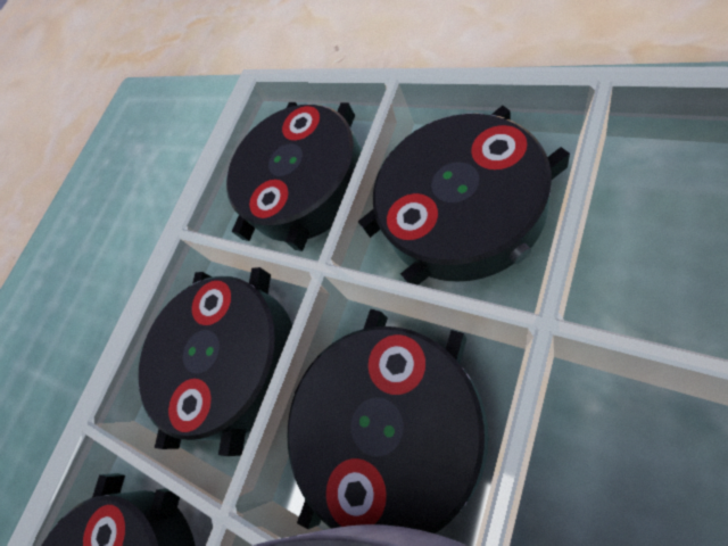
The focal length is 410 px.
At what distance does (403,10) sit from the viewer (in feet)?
0.534

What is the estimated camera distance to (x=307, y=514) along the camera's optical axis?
0.090m

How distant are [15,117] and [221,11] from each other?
14.6cm

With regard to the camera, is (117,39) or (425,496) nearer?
(425,496)

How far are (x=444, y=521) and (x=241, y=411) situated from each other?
53 millimetres

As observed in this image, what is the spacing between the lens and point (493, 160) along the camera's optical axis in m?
0.103

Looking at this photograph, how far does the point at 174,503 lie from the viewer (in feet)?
0.351

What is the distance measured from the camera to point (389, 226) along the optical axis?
0.347 feet

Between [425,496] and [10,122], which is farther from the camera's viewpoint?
[10,122]

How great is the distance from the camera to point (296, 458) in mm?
92

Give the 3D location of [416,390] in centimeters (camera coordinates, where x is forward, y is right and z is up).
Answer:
(8.8, 1.1, -2.6)

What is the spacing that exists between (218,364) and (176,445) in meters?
0.028

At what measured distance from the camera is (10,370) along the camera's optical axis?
0.159 metres

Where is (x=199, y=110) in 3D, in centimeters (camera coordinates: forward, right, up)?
(17.9, -7.2, 7.1)

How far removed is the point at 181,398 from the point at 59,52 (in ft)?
0.881

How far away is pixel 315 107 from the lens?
0.431 feet

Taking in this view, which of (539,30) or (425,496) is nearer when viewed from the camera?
(425,496)

